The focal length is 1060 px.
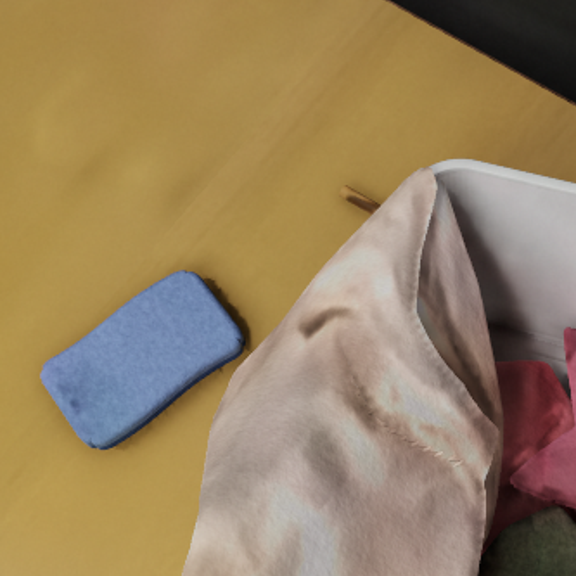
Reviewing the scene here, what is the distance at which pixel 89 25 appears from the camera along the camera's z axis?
0.749 meters

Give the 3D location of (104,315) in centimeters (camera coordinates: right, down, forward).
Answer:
(-11.1, 1.7, 65.4)

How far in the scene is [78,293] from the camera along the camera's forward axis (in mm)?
663

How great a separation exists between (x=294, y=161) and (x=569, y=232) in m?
0.230

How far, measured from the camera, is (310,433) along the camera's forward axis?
0.408 m

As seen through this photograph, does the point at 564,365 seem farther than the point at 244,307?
No

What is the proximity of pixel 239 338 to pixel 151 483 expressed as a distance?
0.097 meters

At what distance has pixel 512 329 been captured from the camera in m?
0.612

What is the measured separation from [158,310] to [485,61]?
0.267m

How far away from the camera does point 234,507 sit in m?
0.386

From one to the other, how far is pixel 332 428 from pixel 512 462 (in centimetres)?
15.5

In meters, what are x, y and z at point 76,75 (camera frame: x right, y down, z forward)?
(-0.139, -0.140, 0.733)

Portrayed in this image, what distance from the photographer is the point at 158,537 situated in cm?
59.1

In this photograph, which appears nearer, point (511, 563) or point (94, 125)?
point (511, 563)

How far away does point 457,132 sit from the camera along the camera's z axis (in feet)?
2.221

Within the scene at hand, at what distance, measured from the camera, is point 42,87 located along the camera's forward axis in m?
0.732

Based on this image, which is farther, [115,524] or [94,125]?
[94,125]

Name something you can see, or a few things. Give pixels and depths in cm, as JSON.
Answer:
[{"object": "beige cloth", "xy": [410, 460], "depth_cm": 42.5}, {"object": "orange plush fruit", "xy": [542, 575], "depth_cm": 48.5}, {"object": "blue sponge", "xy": [104, 376], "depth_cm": 61.7}]
